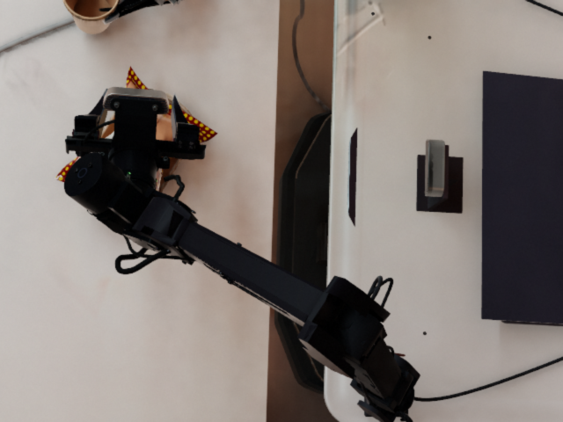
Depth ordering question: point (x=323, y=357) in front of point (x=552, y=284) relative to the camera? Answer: Yep
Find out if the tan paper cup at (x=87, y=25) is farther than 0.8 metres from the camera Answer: Yep
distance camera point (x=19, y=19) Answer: Somewhere near 2.02 metres.
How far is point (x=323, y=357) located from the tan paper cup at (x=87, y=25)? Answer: Close to 0.63 metres.
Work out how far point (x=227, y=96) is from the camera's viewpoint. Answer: 2.03 metres, roughly.
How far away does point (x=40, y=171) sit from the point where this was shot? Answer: I'd say 1.98 metres.
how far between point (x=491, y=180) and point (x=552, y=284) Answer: It comes to 0.17 metres.
